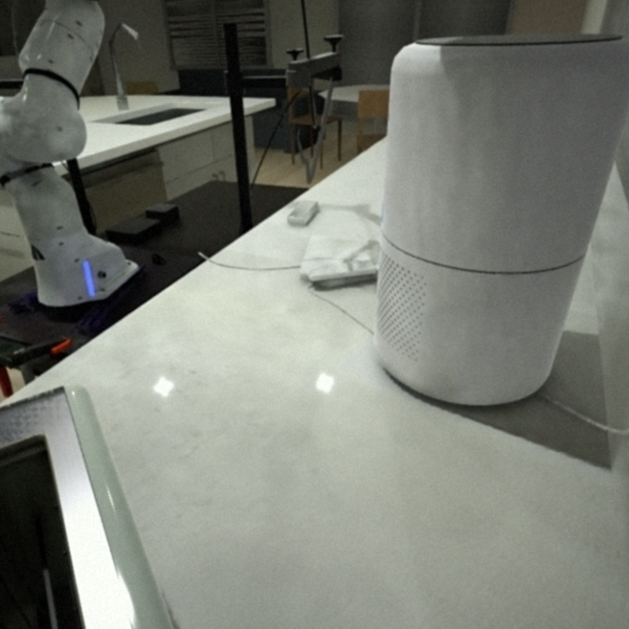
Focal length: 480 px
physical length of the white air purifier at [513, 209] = 0.35 m
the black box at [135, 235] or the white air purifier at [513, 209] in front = the white air purifier
